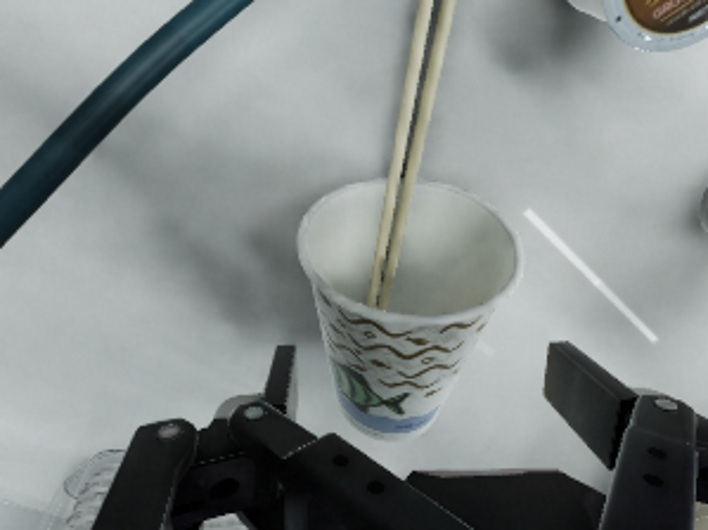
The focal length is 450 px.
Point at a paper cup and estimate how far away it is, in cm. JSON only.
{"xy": [460, 285], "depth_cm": 22.4}
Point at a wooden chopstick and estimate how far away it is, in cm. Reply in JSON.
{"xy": [425, 8], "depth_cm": 17.0}
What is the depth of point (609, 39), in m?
0.184
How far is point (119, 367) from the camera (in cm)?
28.1
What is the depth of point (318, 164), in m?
0.210
